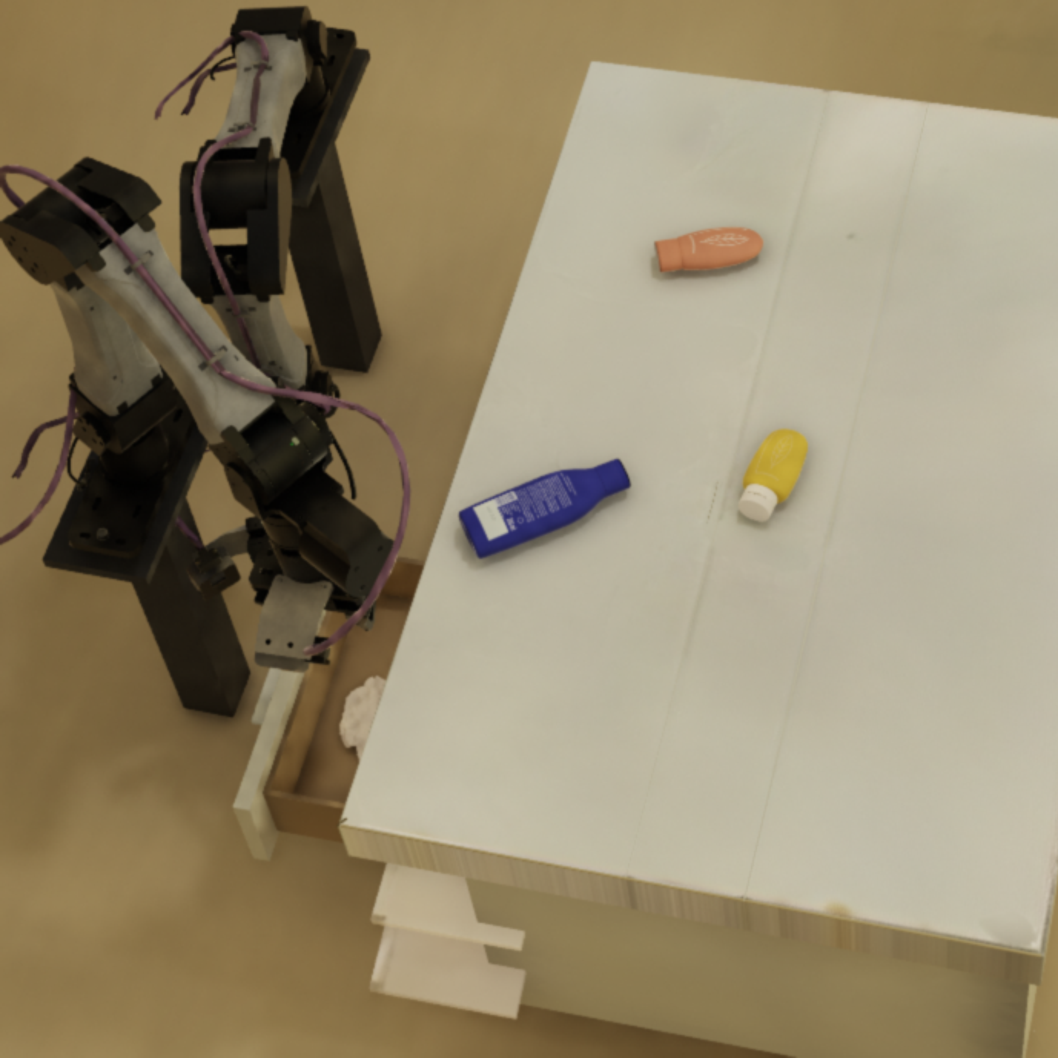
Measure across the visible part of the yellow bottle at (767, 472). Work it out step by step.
Physical size ~ 4.5 cm
Edges: (749, 463), (793, 485)
Size in the image = sqrt((793 - 749)**2 + (485 - 463)**2) = 49 px
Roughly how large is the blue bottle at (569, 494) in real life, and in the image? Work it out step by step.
Physical size ~ 15.7 cm
Edges: (467, 535), (626, 472)
Size in the image = sqrt((626 - 467)**2 + (535 - 472)**2) = 171 px
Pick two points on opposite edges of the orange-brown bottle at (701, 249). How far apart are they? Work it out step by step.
Physical size ~ 10.5 cm
Edges: (655, 256), (763, 241)
Size in the image = sqrt((763 - 655)**2 + (256 - 241)**2) = 109 px
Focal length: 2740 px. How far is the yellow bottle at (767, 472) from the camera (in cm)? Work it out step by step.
Distance = focal length * physical size / size in the image = 2740 * 4.5 / 49 = 251.6 cm
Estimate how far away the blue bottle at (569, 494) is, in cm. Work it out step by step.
Distance = focal length * physical size / size in the image = 2740 * 15.7 / 171 = 251.6 cm
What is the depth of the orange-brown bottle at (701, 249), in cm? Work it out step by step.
Distance = focal length * physical size / size in the image = 2740 * 10.5 / 109 = 263.9 cm
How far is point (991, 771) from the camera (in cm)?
230.9
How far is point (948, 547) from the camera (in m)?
2.44
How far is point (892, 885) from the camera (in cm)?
225.7
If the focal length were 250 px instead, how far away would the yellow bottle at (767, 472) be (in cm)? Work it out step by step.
Distance = focal length * physical size / size in the image = 250 * 4.5 / 49 = 23.0 cm
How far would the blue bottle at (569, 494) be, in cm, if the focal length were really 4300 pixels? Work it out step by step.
Distance = focal length * physical size / size in the image = 4300 * 15.7 / 171 = 394.8 cm
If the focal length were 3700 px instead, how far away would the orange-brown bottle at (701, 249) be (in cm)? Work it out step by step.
Distance = focal length * physical size / size in the image = 3700 * 10.5 / 109 = 356.4 cm
